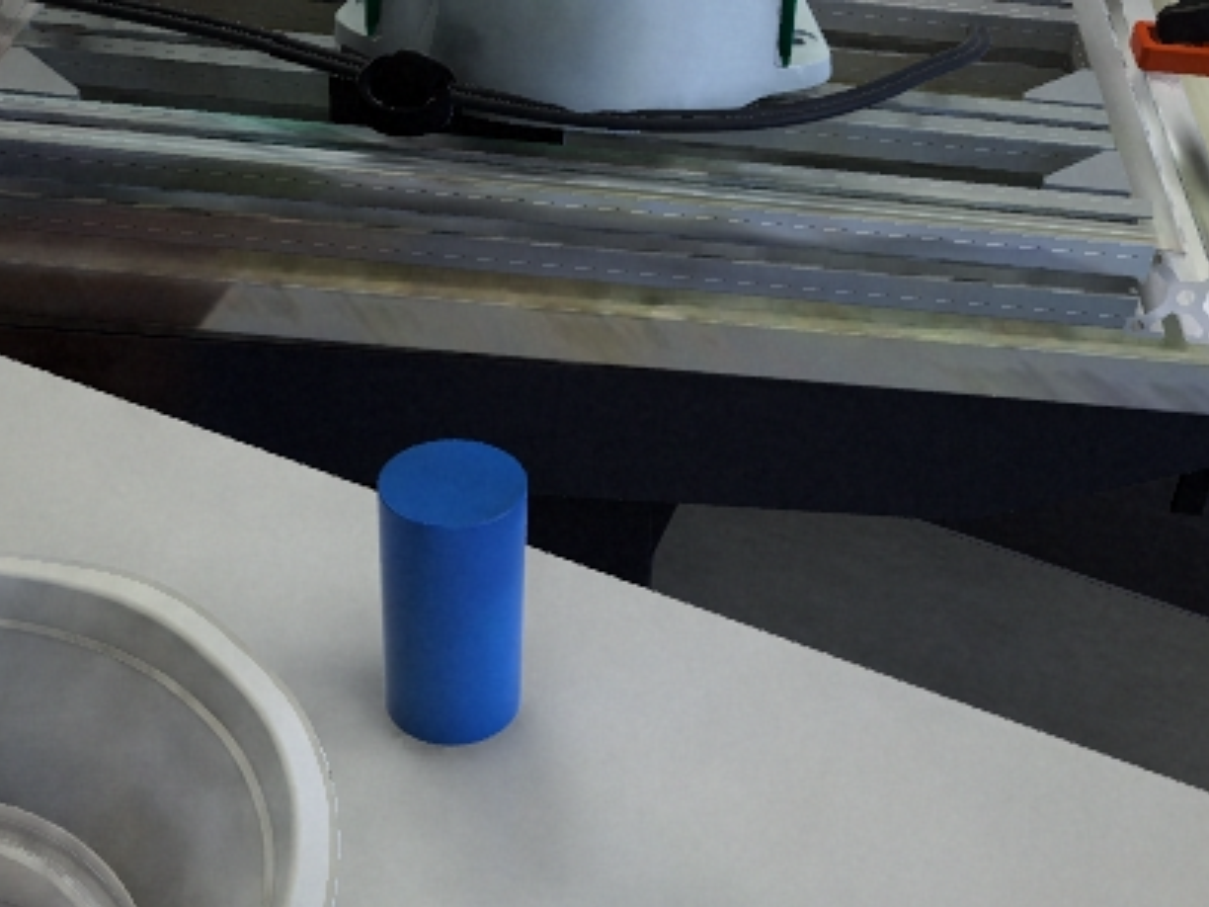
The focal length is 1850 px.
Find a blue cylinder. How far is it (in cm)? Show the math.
Location: (454, 686)
Edges: (451, 438), (451, 746)
Span in the image = 746 - 438 = 308 px
Physical span ~ 6.6 cm
Depth = focal length * physical span / span in the image = 1850 * 6.6 / 308 = 39.6 cm
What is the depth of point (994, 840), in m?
0.385
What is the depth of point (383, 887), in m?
0.360
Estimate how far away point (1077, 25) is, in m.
0.815
